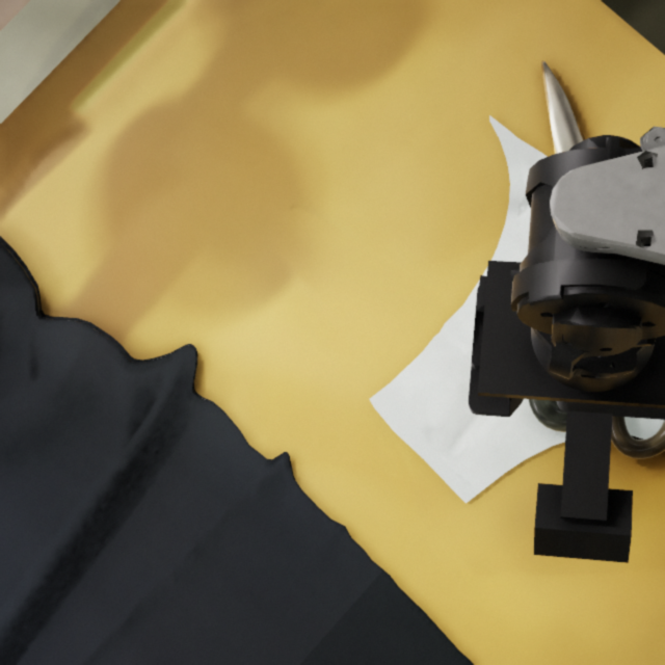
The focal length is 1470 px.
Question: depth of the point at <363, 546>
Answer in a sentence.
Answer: The distance from the camera to the point at <363, 546> comes out to 89.4 centimeters.

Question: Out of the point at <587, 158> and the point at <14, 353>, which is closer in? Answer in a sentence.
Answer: The nearer to the camera, of the point at <587, 158> and the point at <14, 353>, is the point at <587, 158>.

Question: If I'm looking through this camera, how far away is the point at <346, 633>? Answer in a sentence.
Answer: From the viewpoint of this photo, the point at <346, 633> is 88.5 centimeters away.

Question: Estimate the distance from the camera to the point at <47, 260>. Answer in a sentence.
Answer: Looking through the camera, the point at <47, 260> is about 95.4 centimeters away.

